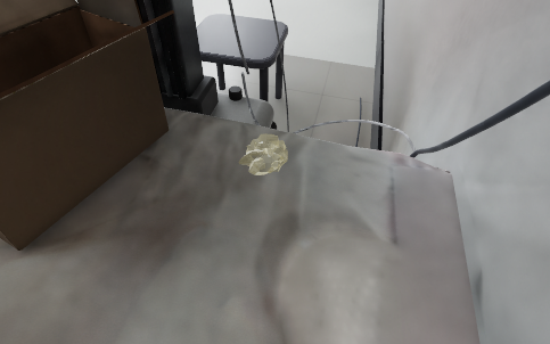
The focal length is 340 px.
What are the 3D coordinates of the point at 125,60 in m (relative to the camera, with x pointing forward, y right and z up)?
(0.353, -0.155, 0.115)

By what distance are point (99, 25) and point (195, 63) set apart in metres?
0.48

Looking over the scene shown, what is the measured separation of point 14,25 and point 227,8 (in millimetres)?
1835

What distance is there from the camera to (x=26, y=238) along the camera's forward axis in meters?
0.33

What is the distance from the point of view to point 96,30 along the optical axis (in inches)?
15.75

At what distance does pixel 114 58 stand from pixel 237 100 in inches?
26.38

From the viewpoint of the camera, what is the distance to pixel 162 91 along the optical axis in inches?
34.37

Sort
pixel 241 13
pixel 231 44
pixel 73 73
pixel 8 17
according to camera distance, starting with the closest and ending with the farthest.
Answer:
1. pixel 73 73
2. pixel 8 17
3. pixel 231 44
4. pixel 241 13

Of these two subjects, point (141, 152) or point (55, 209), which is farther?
point (141, 152)

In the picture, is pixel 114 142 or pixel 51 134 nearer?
pixel 51 134

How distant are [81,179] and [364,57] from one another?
153.5 centimetres

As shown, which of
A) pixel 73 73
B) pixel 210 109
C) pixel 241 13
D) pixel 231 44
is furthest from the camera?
pixel 241 13

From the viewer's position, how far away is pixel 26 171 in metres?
0.30

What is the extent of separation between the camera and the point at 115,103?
362 millimetres

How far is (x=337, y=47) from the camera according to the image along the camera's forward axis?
169.9 cm

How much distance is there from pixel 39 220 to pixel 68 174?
51mm

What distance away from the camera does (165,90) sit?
34.17 inches

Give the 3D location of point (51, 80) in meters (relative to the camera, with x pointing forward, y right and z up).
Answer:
(0.294, -0.192, 0.079)

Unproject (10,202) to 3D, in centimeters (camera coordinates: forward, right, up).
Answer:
(30.1, -23.4, -2.7)

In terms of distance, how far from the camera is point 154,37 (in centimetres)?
74.9

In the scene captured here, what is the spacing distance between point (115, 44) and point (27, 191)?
0.528 feet

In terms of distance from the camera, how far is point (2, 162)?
28.3 cm
